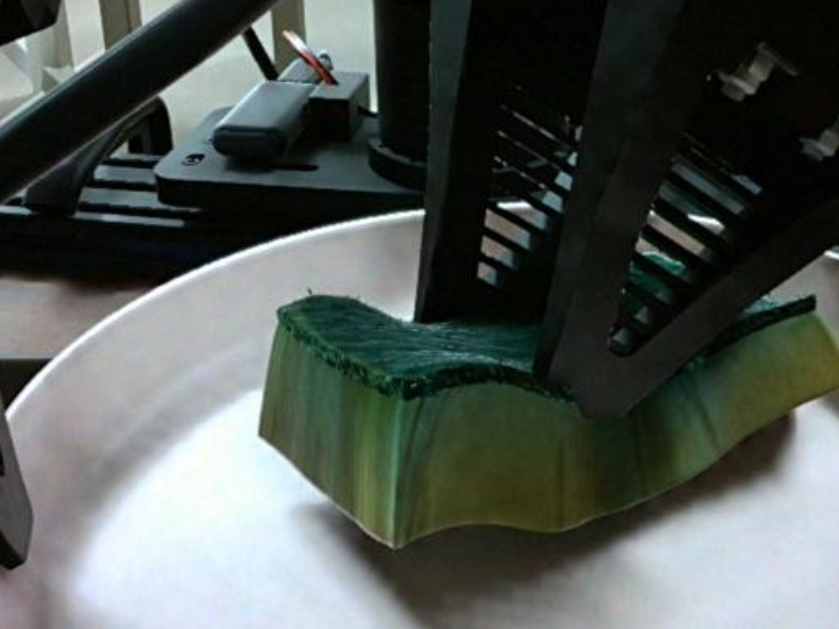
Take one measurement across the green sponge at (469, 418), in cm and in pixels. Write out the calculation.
Physical size ≈ 9.3 cm
Edges: (258, 418), (776, 418)
Size in pixels = 776 − 258 = 518 px
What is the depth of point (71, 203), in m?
0.46
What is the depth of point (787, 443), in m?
0.27
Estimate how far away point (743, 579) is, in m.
0.23
